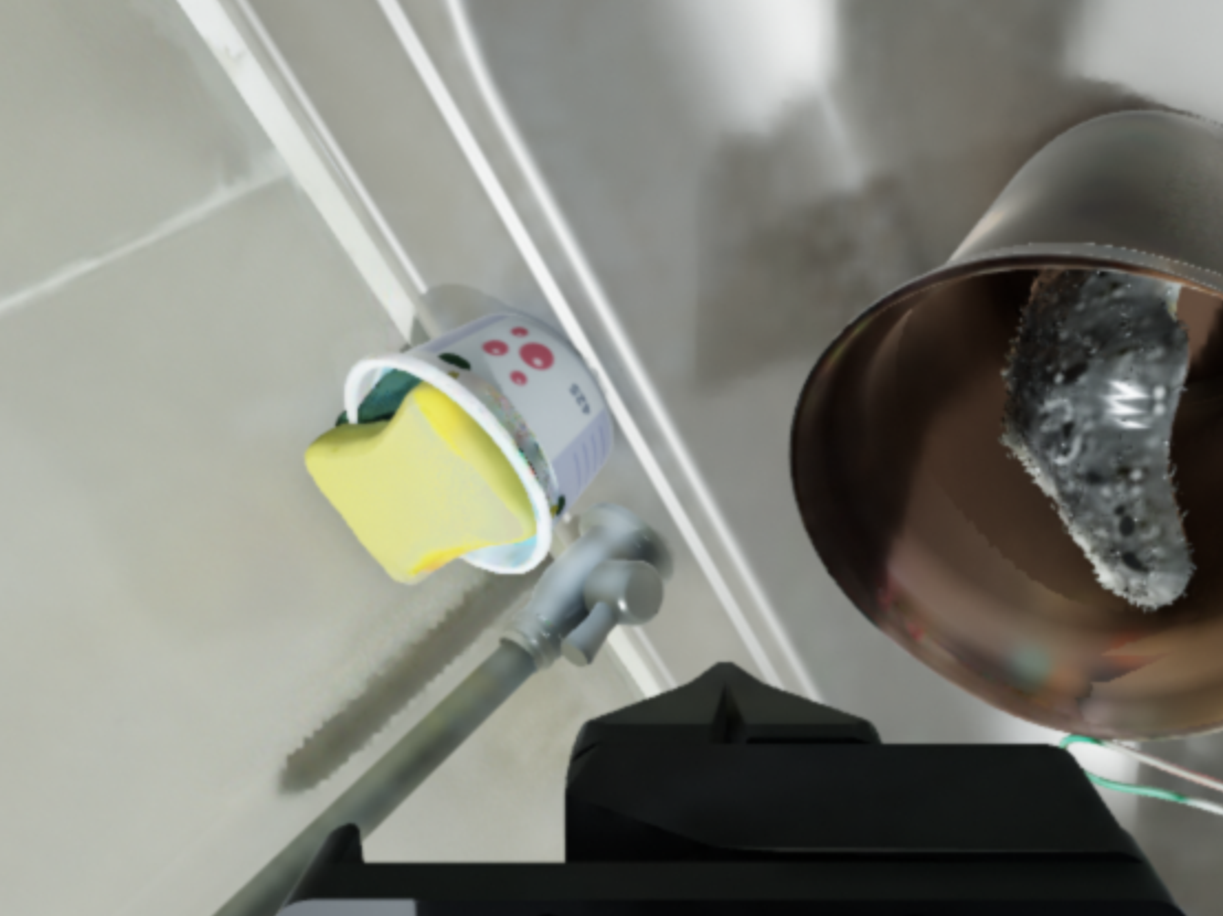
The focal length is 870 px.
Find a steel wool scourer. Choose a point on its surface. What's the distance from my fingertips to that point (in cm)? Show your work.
Where the fingertips would meet: at (725, 689), depth ≈ 20.1 cm
Steel wool scourer: at (1071, 382), depth ≈ 26.3 cm
Forward = object depth − fingertip depth = 26.3 − 20.1 = 6.2 cm
Right of the fingertips ≈ 10.5 cm
Down from the fingertips ≈ -7.8 cm
Straight-line distance = √(forward² + right² + down²) = √(6.2² + 10.5² + (-7.8)²) = 14.5 cm
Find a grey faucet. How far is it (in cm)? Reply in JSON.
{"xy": [561, 594], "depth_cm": 36.2}
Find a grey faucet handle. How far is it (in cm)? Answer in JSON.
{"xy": [621, 583], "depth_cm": 34.9}
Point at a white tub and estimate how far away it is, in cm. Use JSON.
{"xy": [566, 446], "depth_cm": 31.8}
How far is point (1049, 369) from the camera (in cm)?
27.1
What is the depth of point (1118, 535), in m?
0.258
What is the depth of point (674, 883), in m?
0.097
